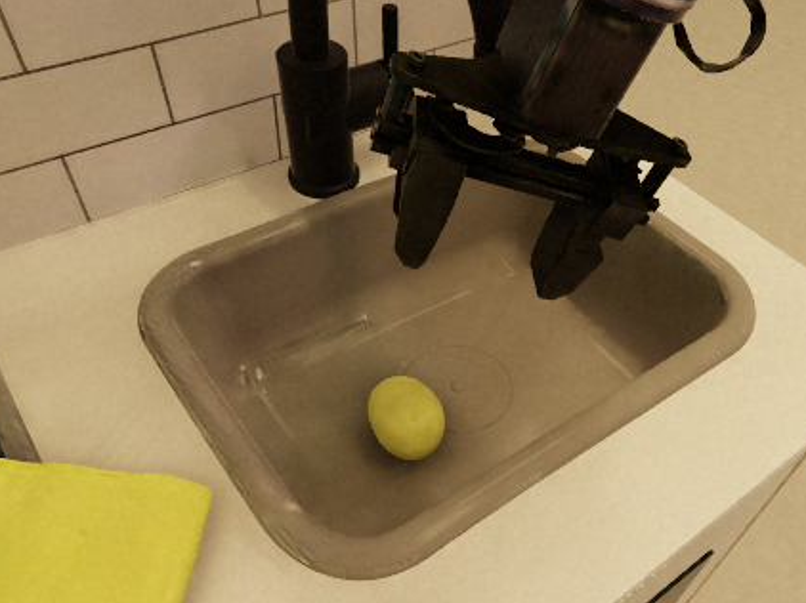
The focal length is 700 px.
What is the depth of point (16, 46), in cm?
26.6
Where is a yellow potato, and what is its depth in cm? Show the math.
Location: (409, 434)
Edges: (387, 379), (425, 455)
Apparent size = sqrt((425 - 387)^2 + (455 - 379)^2) = 85 px
Real size ≈ 4.0 cm
Distance = focal length * real size / apparent size = 700 * 4.0 / 85 = 32.9 cm
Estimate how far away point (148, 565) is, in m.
0.214
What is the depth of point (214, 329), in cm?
33.1
